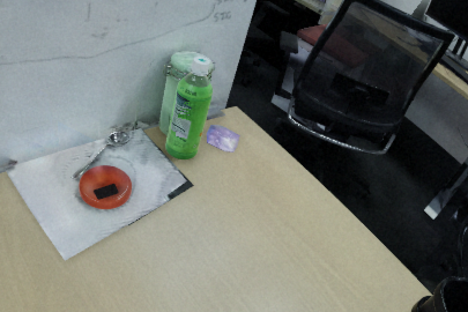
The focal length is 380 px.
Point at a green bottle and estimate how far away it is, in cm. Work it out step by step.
Position in the image: (190, 118)
Opposite edges: (173, 103), (207, 112)
Size in pixels = sqrt((207 - 173)^2 + (112 - 103)^2) = 35 px
True size: about 6.4 cm
Depth = focal length * true size / size in pixels = 380 * 6.4 / 35 = 69.5 cm
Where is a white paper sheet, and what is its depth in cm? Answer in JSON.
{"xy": [49, 182], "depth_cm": 62.5}
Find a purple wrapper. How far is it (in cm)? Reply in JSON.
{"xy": [222, 136], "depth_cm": 81.5}
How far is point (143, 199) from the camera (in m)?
0.647
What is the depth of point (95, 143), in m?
0.719
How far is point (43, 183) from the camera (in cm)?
62.0
